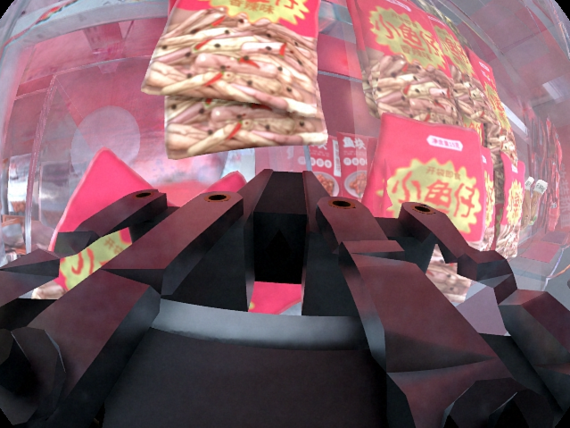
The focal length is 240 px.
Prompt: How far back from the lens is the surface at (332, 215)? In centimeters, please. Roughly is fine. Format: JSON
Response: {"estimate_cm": 4}

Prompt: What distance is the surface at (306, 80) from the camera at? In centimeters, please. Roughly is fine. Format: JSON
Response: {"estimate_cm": 10}

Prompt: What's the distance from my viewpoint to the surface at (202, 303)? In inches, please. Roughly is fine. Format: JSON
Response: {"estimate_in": 2}

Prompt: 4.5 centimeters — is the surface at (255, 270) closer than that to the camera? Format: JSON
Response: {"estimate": false}

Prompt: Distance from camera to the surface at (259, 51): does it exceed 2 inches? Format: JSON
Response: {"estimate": true}

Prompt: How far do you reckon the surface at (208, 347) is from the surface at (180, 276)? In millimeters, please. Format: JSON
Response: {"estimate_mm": 11}

